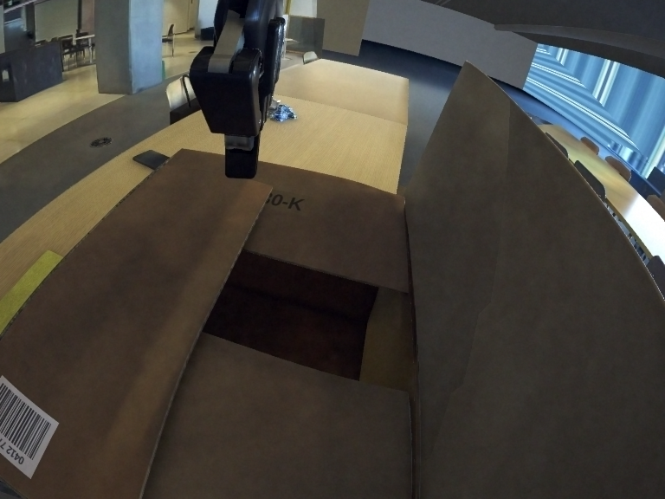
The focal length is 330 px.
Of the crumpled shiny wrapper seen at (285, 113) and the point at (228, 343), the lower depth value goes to the point at (228, 343).
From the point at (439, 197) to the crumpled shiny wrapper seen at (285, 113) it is 1217 mm.
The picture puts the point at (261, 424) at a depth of 195 mm.
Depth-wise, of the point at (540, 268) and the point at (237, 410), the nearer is the point at (540, 268).
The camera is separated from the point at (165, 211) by 337 mm.
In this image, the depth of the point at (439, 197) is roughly 306 mm.
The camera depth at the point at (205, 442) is 177 mm.
